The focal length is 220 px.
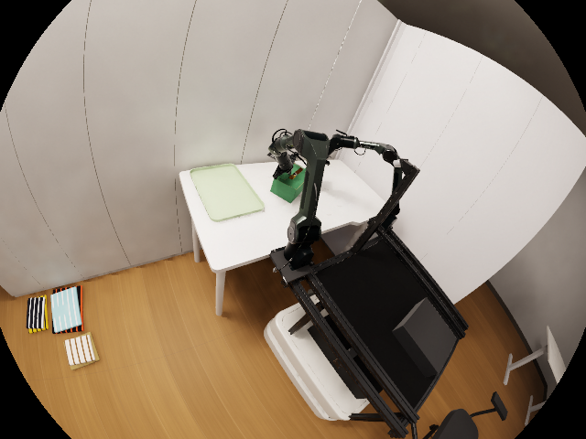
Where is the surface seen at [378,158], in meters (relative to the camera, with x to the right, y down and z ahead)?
(0.596, -0.424, 1.377)

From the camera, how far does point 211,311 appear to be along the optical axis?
1.249 meters

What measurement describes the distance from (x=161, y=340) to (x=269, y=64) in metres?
1.622

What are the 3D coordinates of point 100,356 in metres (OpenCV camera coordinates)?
(-1.164, 0.826, 0.727)

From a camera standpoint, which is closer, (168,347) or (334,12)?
(334,12)

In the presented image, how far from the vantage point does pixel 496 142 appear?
2.342 ft

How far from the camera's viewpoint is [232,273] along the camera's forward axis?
1500 mm

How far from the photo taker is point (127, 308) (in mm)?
1023

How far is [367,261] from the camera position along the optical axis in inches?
36.12

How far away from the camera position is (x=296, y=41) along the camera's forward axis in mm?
777

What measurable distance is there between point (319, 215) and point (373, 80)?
1.019 meters

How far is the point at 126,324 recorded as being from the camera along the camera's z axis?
0.954 meters

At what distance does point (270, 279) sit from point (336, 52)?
1574 millimetres

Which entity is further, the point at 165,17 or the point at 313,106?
the point at 313,106

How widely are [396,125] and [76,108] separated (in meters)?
1.700

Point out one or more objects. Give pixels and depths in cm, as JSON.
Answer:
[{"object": "green tray", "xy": [220, 187], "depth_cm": 98.3}, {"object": "folded laundry", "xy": [66, 306], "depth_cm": 75.9}]

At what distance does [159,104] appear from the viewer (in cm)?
68.3

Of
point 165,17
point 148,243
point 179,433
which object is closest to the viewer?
point 165,17
